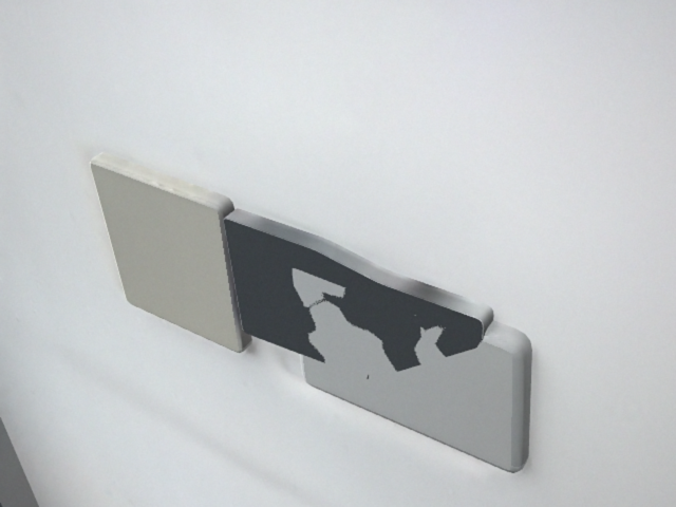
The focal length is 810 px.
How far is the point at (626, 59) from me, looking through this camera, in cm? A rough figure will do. 22
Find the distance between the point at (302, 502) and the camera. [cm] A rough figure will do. 46
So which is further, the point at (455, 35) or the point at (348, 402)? point at (348, 402)
